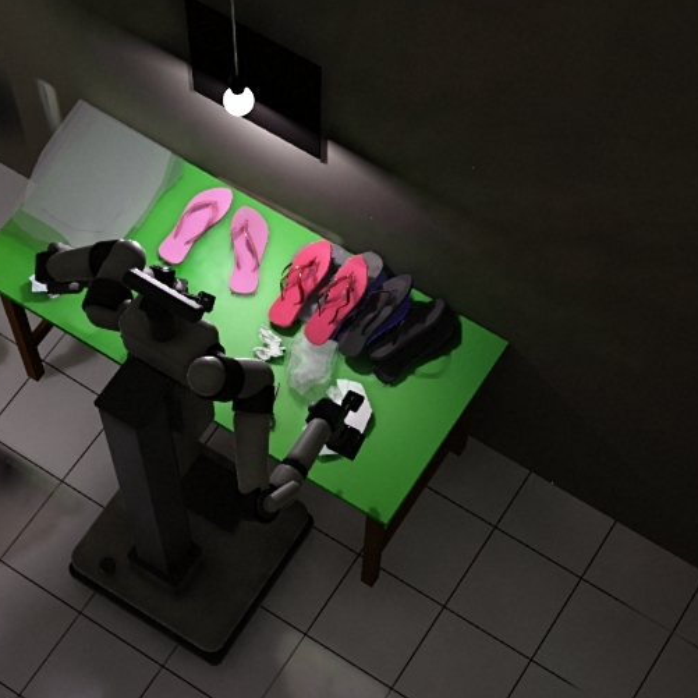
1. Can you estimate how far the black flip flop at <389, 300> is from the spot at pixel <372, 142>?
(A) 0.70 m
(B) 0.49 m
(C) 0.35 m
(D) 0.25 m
(B)
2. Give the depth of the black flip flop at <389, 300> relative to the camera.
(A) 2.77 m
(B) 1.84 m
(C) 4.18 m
(C)
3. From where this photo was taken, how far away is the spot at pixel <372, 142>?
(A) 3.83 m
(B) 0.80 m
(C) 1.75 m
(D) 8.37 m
(A)
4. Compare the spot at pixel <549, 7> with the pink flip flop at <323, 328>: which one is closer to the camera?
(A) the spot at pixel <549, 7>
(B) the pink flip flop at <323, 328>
(A)
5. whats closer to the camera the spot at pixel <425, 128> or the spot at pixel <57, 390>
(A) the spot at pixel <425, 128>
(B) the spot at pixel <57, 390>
(A)
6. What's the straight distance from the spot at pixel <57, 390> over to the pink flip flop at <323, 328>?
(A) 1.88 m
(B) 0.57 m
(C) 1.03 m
(C)
